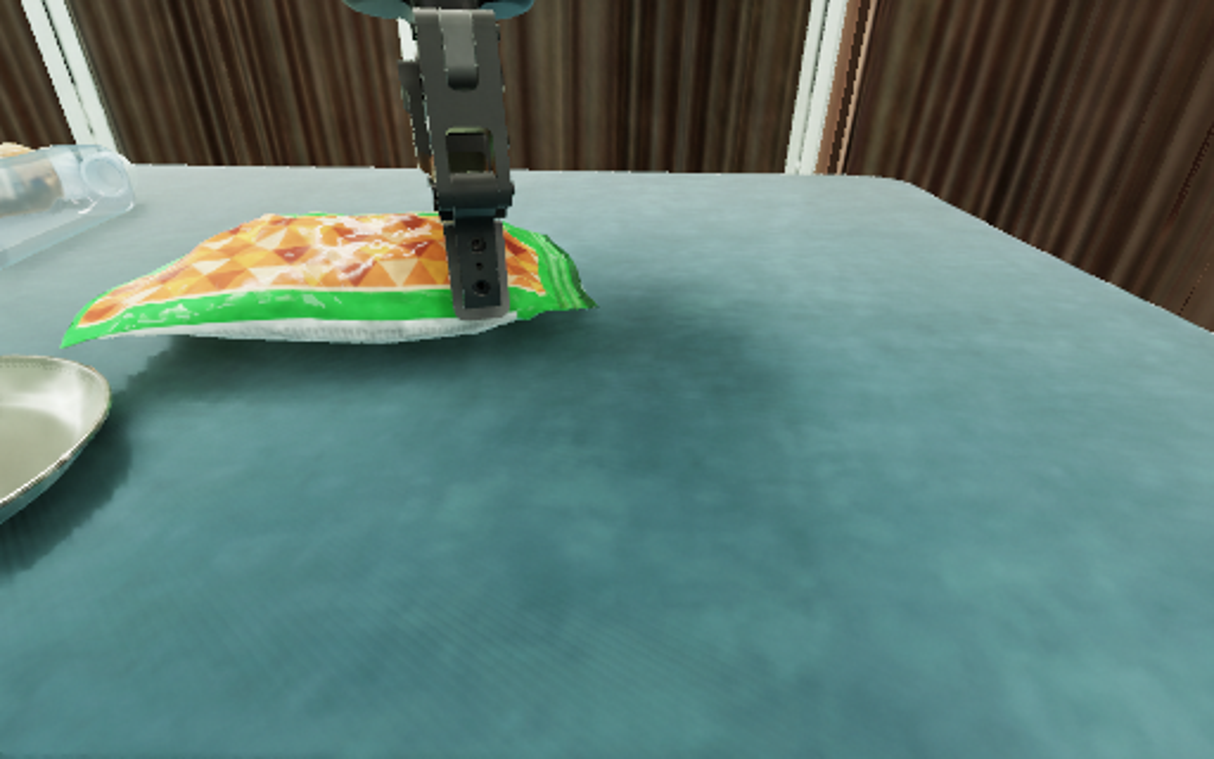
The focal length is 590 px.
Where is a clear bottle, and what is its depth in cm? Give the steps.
Position in the image: (72, 200)
Edges: (32, 152), (71, 236)
Size in the image = √((71 - 32)² + (236 - 152)²) = 93 px
Real size ≈ 6.3 cm
Depth = focal length × real size / size in the image = 590 × 6.3 / 93 = 40.0 cm
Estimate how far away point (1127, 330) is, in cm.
29.6
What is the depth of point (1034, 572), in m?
0.158
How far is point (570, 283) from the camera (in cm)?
28.0
